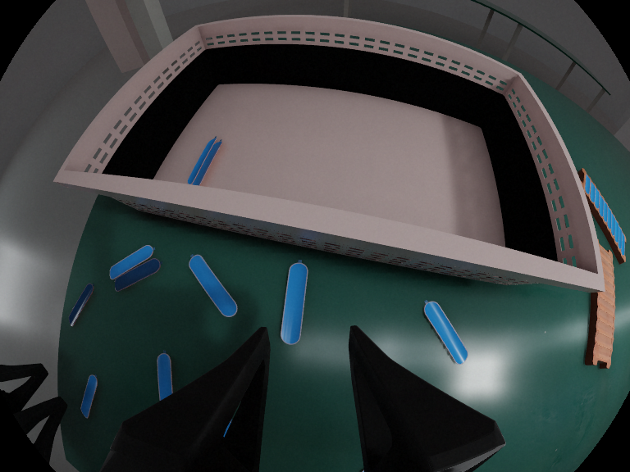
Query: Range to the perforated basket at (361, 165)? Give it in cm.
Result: Somewhere near 21.5cm.
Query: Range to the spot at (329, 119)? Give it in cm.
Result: Somewhere near 24.1cm.
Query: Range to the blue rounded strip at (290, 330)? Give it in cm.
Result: Somewhere near 16.4cm.
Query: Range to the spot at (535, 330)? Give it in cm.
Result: Somewhere near 15.3cm.
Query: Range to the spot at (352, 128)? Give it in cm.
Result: Somewhere near 23.5cm.
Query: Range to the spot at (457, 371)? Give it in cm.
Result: Somewhere near 14.7cm.
